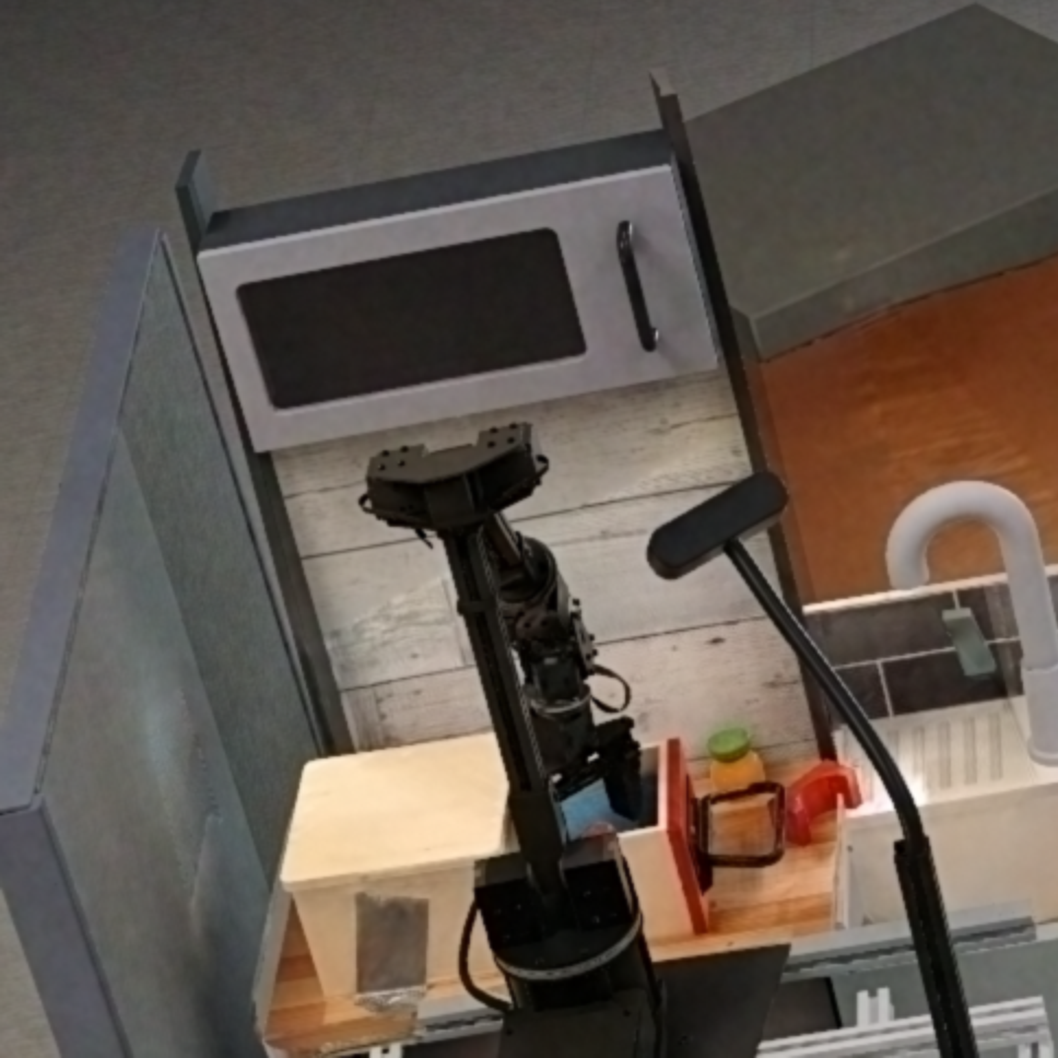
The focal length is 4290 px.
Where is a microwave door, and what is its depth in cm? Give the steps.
Position in the image: (313, 363)
Endpoints: (225, 353), (694, 266)
Span in pixels = sqrt((694 - 225)^2 + (353 - 266)^2) = 477 px
Real span: about 31.9 cm
Depth = focal length * real span / span in pixels = 4290 * 31.9 / 477 = 286.9 cm
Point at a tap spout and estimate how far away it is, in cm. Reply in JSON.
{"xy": [962, 499], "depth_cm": 288.2}
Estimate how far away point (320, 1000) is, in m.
2.903
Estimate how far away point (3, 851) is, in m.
2.640
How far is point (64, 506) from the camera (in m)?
2.975
